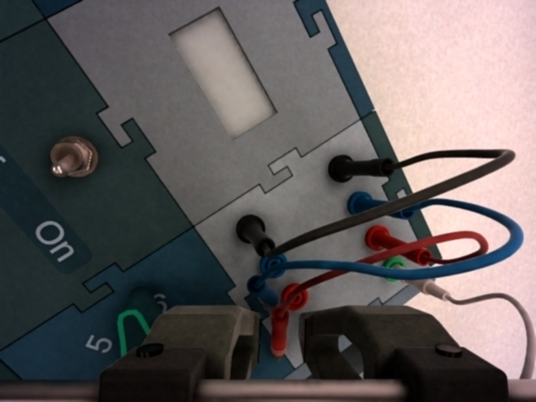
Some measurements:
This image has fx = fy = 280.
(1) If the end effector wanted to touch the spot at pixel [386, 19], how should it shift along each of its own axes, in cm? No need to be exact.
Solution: 9 right, then 21 up, then 6 forward
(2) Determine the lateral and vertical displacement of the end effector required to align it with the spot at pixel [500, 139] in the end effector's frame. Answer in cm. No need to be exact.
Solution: 21 right, then 13 up
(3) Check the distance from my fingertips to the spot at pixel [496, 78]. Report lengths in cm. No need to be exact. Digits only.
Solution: 29
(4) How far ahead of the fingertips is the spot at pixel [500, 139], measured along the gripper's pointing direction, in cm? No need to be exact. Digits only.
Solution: 11
